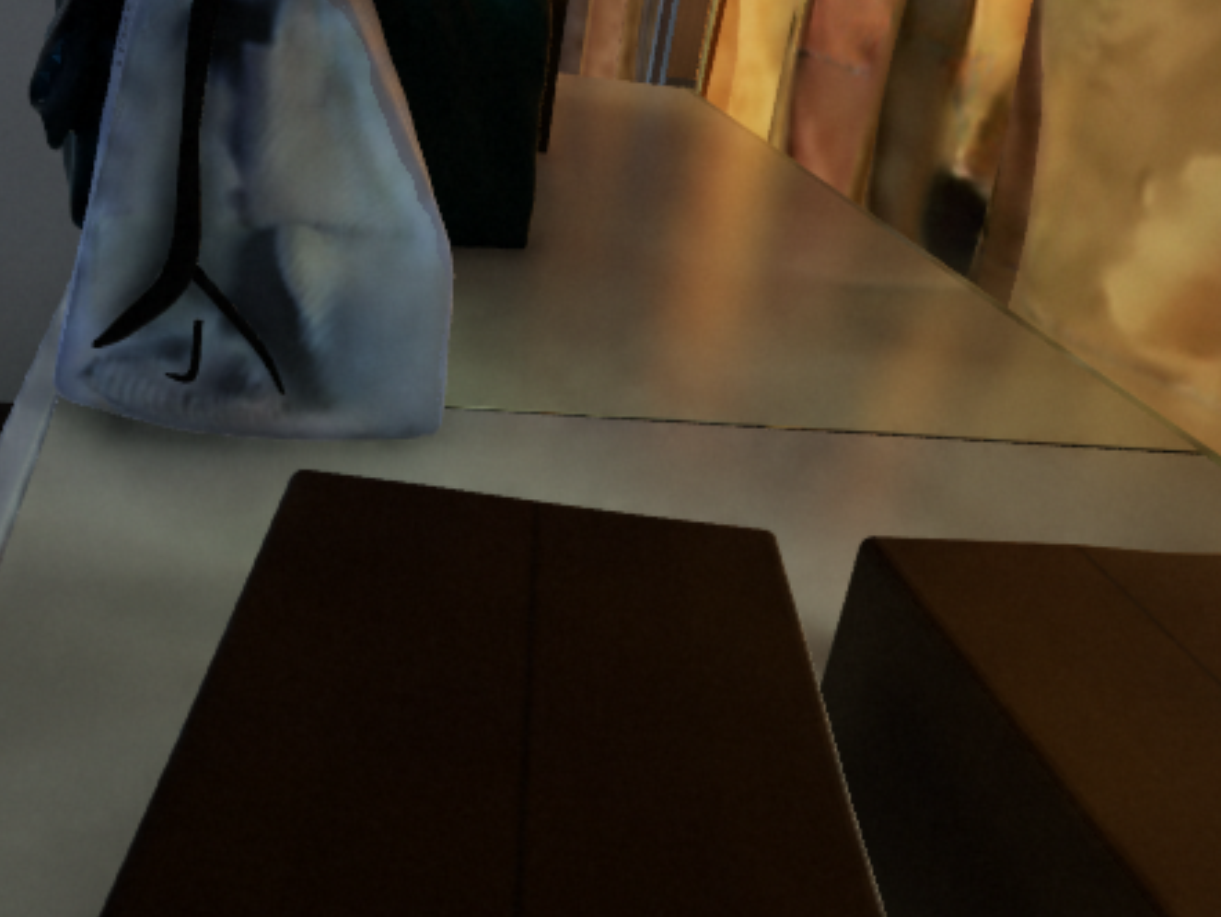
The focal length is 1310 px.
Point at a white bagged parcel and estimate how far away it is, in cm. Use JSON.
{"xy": [222, 233], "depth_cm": 32.5}
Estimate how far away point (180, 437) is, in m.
0.358
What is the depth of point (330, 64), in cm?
30.9
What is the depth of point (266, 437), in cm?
36.3
